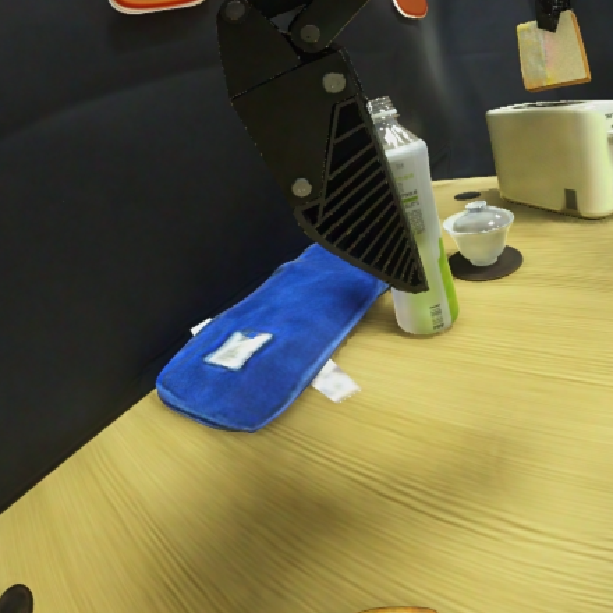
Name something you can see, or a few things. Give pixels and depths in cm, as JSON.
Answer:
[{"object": "white teacup lid", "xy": [492, 220], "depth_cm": 36.0}, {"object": "blue towel", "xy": [258, 348], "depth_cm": 33.9}, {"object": "bread slice", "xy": [539, 63], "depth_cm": 32.2}, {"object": "cream toaster", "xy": [557, 153], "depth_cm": 39.7}]

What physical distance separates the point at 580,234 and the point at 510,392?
30.4 cm

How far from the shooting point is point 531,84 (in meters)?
0.345

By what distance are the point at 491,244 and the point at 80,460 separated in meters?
0.516

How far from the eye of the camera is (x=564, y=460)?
17.2cm

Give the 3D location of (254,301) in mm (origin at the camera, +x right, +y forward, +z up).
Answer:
(-62, 433, 6)

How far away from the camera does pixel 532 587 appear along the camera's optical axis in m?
0.119

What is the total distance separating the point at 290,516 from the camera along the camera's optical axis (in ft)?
0.703

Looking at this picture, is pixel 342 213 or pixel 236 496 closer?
pixel 342 213

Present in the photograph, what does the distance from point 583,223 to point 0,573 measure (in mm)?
805

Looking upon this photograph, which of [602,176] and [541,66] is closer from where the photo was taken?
[541,66]

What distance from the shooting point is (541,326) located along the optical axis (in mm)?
282

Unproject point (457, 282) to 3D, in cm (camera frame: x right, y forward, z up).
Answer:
(17.4, 39.9, 2.8)

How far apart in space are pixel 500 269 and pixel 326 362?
22.9 centimetres

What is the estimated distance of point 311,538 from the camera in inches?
7.68

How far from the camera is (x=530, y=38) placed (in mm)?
317

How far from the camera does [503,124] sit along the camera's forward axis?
0.470m

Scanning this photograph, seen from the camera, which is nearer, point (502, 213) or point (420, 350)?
point (420, 350)
